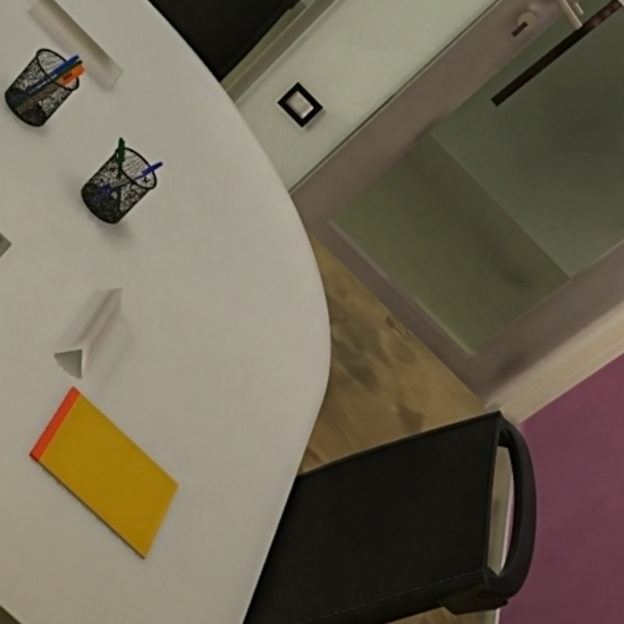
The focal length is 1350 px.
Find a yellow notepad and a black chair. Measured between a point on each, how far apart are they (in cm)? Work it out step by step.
Yellow notepad: at (106, 475), depth ≈ 187.3 cm
Black chair: at (374, 565), depth ≈ 187.7 cm
Gap across the image ≈ 39.3 cm
Depth gap = 187.7 − 187.3 = 0.4 cm
Total distance = √(gap across the image² + depth gap²) = √(39.3² + 0.4²) = 39.3 cm
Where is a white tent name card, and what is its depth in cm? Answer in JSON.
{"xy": [106, 315], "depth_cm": 203.6}
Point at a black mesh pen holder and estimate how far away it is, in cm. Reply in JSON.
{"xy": [32, 119], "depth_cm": 226.4}
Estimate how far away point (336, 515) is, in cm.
205.3
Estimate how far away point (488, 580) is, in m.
1.723
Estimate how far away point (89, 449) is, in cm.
188.1
